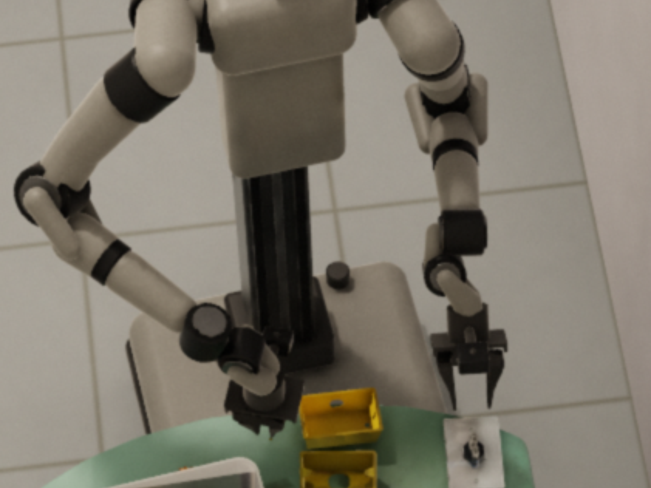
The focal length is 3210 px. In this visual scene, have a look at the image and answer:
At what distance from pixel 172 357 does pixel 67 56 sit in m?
0.836

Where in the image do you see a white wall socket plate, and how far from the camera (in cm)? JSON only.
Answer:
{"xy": [472, 450], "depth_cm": 446.4}

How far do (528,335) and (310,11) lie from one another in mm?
1407

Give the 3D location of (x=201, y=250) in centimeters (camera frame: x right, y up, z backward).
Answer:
(-21.7, -1.2, -562.3)

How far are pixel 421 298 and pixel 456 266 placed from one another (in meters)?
1.216

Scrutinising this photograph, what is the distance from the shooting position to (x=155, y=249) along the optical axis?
5627 mm

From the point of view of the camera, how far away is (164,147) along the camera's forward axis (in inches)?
226.37

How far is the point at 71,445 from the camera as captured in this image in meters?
5.408

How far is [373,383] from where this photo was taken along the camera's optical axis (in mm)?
5226

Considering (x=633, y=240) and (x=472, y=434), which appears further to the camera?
(x=633, y=240)

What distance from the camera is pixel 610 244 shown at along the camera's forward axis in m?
5.494

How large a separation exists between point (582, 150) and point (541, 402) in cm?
52.3

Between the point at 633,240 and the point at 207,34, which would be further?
the point at 633,240

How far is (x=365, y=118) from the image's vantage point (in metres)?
5.776

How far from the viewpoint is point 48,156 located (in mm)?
4287

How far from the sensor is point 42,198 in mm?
4283

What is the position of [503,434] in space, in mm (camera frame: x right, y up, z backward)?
(250, -268, -4513)

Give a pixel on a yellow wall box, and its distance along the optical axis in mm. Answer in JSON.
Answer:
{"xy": [347, 430], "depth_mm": 4519}

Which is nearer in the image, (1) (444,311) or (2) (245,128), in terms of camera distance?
(2) (245,128)
